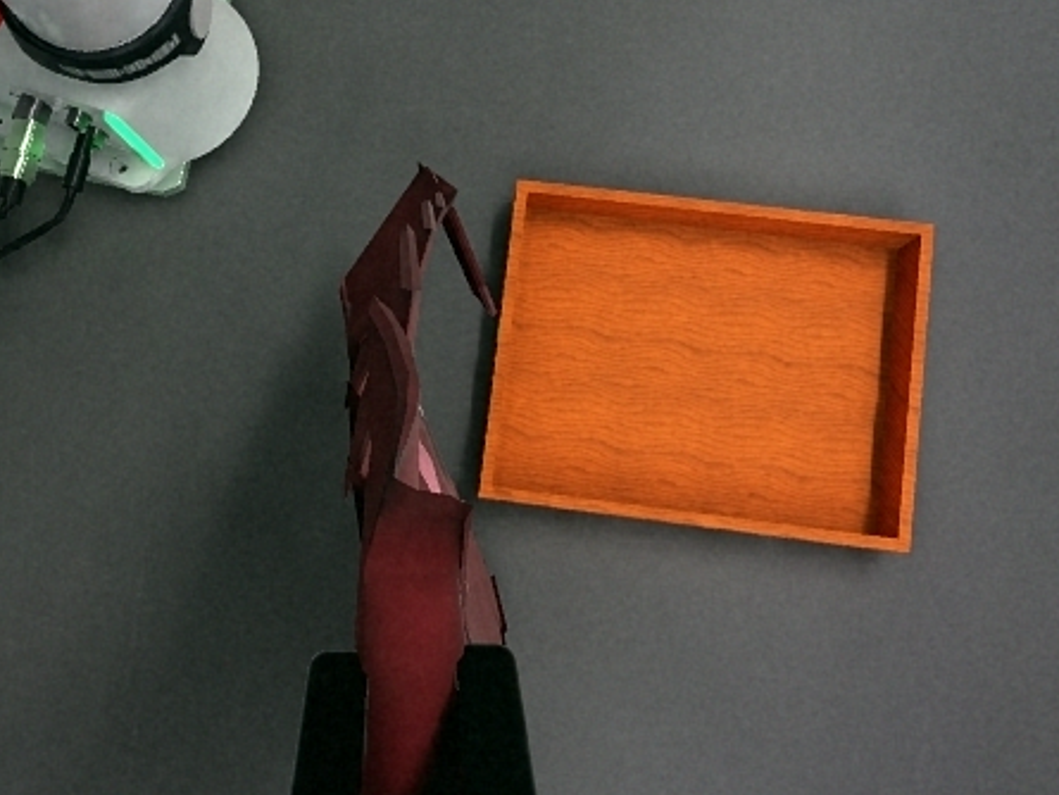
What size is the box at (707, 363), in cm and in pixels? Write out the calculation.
Physical size ≈ 28.9 cm
Endpoints: (497, 338), (920, 389)
Size in pixels = √((920 − 497)² + (389 − 338)²) = 426 px
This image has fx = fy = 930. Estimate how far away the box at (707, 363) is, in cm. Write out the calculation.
Depth = focal length × physical size / size in pixels = 930 × 28.9 / 426 = 63.1 cm
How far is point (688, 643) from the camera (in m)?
0.656
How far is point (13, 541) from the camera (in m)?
0.687
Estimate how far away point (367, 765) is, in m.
0.091
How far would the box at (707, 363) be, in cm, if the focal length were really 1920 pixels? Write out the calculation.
Depth = focal length × physical size / size in pixels = 1920 × 28.9 / 426 = 130.3 cm
